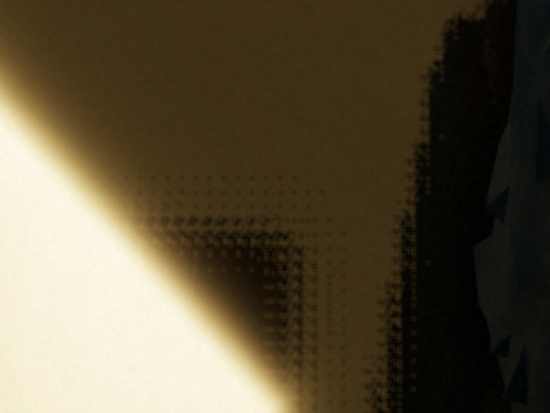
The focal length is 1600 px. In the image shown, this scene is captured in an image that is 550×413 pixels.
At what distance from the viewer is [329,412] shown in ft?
0.275

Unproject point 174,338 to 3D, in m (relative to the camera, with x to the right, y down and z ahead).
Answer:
(-0.005, 0.007, 0.084)

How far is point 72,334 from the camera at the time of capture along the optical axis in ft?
0.274

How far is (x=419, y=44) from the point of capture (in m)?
0.086

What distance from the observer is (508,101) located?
86mm

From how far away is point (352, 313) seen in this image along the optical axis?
0.084 metres

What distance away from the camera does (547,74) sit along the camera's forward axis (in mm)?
69

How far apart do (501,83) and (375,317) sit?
0.014 meters

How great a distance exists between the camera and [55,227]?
8.4cm

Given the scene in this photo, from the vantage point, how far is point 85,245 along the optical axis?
84 mm

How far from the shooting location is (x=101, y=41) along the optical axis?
3.35 inches

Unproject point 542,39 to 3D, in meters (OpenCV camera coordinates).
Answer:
(0.012, -0.007, 0.071)

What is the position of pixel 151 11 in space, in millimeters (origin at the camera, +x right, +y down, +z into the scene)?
(-7, -10, 86)

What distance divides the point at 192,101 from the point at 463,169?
1.5 centimetres
